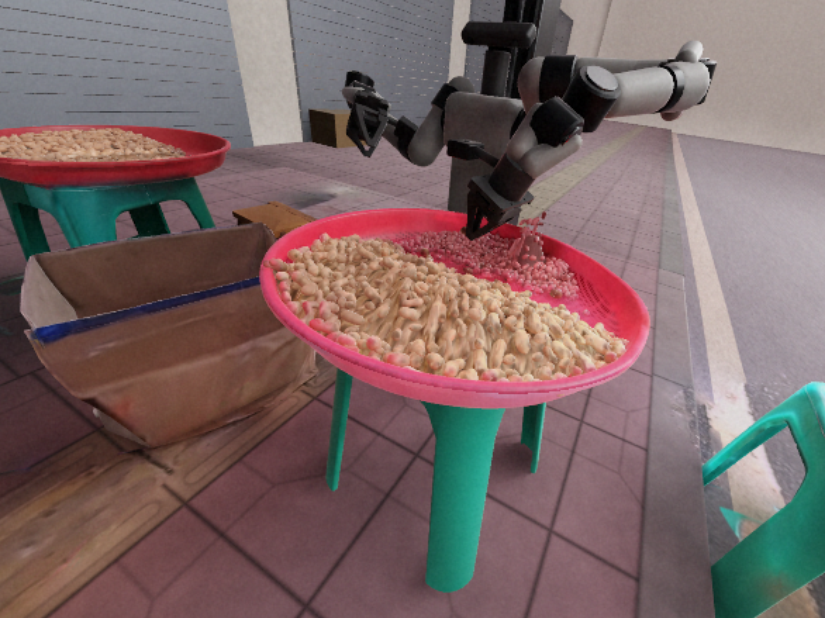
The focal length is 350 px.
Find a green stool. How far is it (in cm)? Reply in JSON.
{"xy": [455, 507], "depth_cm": 49.9}
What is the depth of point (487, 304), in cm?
39.0
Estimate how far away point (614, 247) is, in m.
2.068
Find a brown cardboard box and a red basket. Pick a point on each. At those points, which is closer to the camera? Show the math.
Brown cardboard box: pixel (194, 342), depth ≈ 69.5 cm
Red basket: pixel (603, 293), depth ≈ 57.5 cm
Comparison: 57.5 < 69.5
Answer: red basket
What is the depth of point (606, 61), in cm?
65.5
